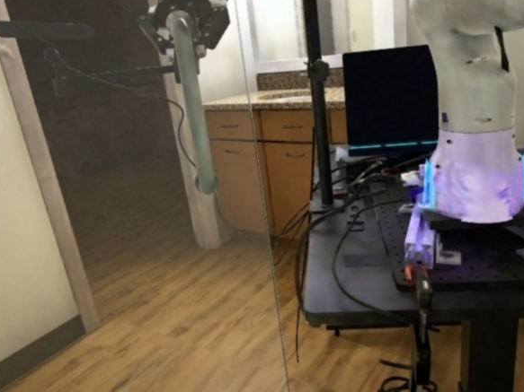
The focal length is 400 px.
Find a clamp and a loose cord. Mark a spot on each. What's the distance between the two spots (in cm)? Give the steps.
Clamp: pixel (423, 349), depth ≈ 52.5 cm
Loose cord: pixel (394, 316), depth ≈ 53.8 cm
Difference across the image ≈ 5.2 cm
Depth difference = 53.8 − 52.5 = 1.3 cm
Distance = √(difference across the image² + depth difference²) = √(5.2² + 1.3²) = 5.4 cm
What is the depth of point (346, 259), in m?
0.685
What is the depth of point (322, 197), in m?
0.905
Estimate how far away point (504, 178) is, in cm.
60.9
